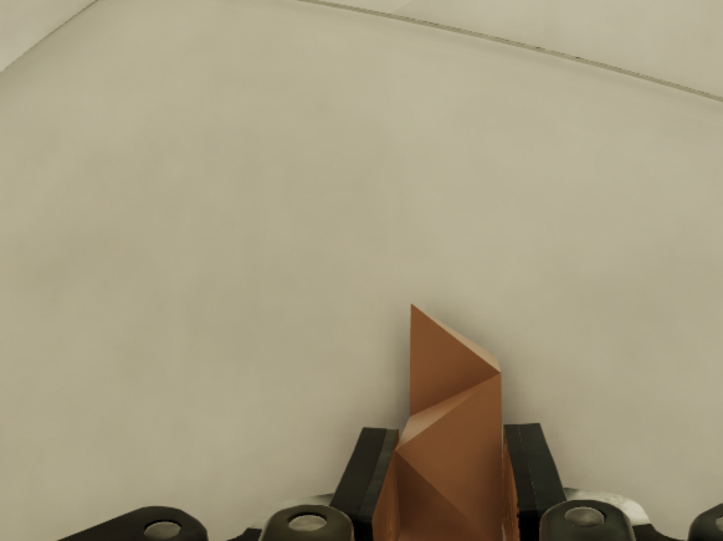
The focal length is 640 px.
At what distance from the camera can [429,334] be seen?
0.132 meters

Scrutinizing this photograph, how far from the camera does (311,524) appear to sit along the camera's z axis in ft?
0.265

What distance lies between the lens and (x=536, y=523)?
83 millimetres

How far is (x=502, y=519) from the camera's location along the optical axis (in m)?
0.104
